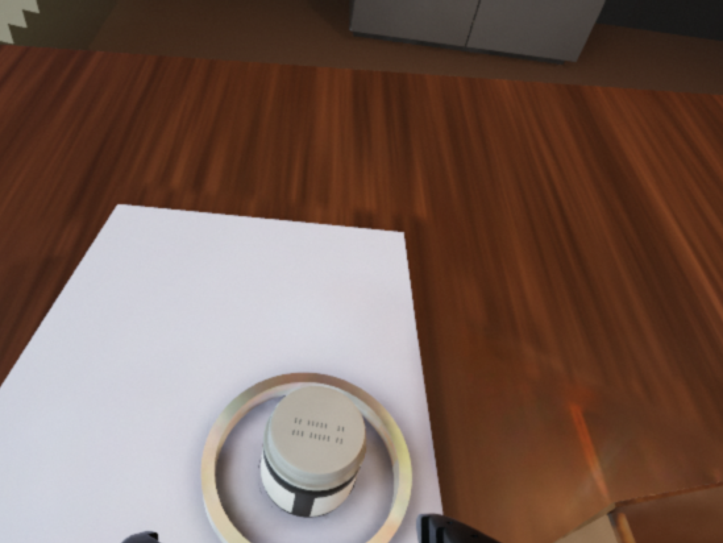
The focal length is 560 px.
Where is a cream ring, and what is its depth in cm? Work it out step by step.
Position in the image: (219, 519)
Edges: (201, 471), (410, 471)
Apparent size = 410 - 201 = 209 px
Physical size: about 9.0 cm
Distance from the camera = focal length * physical size / apparent size = 560 * 9.0 / 209 = 24.1 cm
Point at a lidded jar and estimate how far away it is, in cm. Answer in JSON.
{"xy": [314, 500], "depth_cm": 22.0}
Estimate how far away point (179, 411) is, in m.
0.26
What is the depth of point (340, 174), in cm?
39.9
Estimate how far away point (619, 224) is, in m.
0.40
